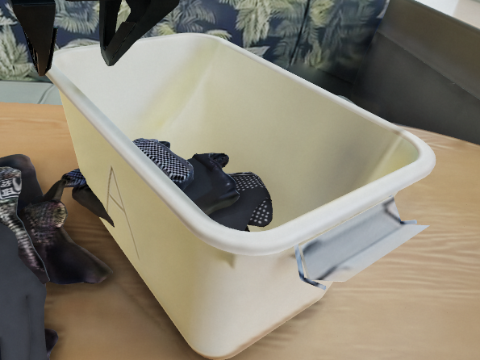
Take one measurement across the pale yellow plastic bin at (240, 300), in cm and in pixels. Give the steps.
Physical size ~ 21.7 cm
Edges: (107, 229), (318, 87)
Size in pixels = sqrt((318 - 107)**2 + (229 - 87)**2) = 254 px
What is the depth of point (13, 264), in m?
0.268
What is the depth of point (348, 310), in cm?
32.6
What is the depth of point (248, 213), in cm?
33.4
